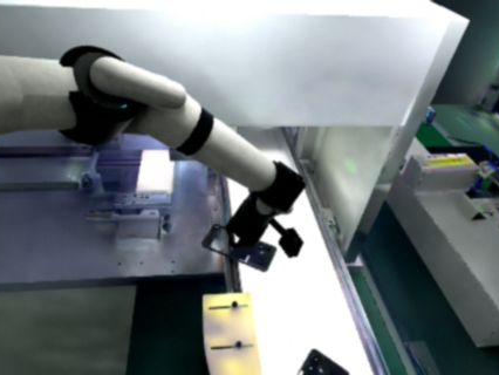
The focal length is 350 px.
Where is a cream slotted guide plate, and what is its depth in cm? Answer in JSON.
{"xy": [245, 342], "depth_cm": 64.2}
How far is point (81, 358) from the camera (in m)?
1.128
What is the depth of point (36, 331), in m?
0.992
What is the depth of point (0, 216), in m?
0.965
